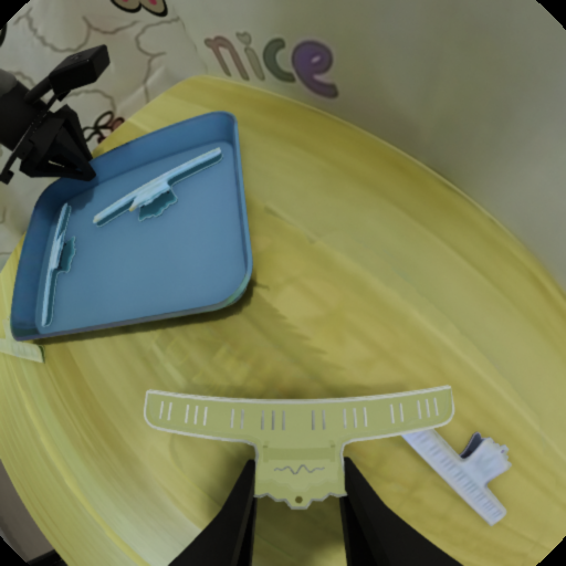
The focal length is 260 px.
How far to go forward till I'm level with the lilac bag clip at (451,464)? 10 mm
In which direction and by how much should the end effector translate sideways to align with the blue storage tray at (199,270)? 68 mm to the left
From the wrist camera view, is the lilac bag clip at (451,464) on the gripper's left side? no
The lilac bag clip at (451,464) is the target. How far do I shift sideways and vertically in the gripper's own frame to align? 106 mm to the right; 49 mm down
